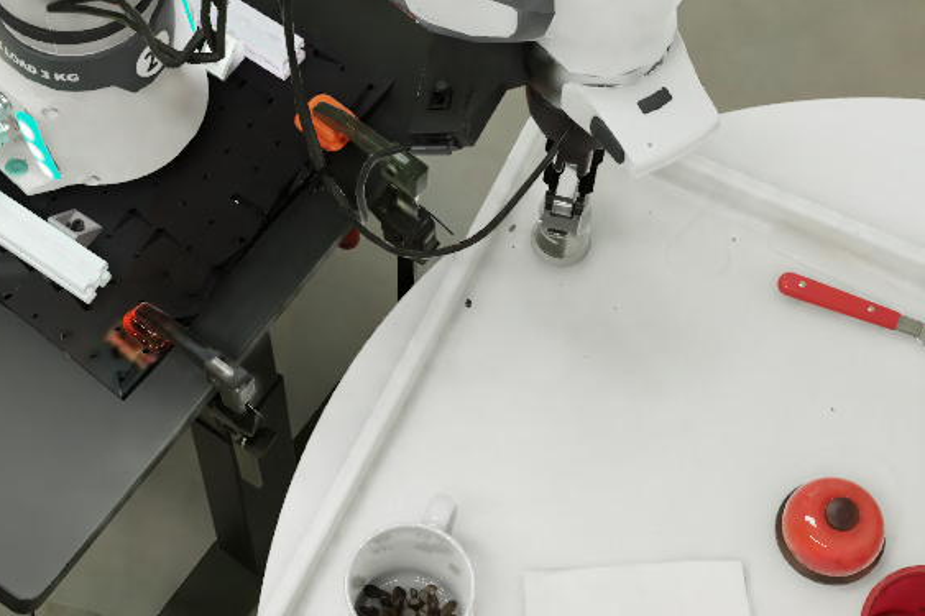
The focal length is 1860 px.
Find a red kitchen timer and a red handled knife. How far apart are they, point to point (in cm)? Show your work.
Red kitchen timer: at (827, 511), depth ≈ 120.6 cm
Red handled knife: at (833, 303), depth ≈ 131.1 cm
Offset in the image plane ≈ 13.5 cm
Depth offset = 131.1 − 120.6 = 10.5 cm
Distance = √(offset in the image plane² + depth offset²) = √(13.5² + 10.5²) = 17.1 cm
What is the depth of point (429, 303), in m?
1.342
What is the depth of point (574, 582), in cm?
123.2
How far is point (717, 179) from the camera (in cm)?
134.9
